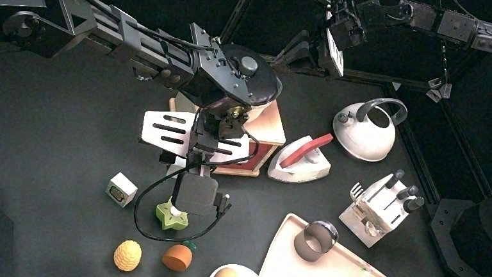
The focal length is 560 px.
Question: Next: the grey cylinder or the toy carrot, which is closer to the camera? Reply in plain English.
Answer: Closer: the toy carrot

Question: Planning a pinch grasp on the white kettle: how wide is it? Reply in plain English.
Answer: About 12.0 cm across.

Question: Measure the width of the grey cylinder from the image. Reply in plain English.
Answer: roughly 5.4 cm

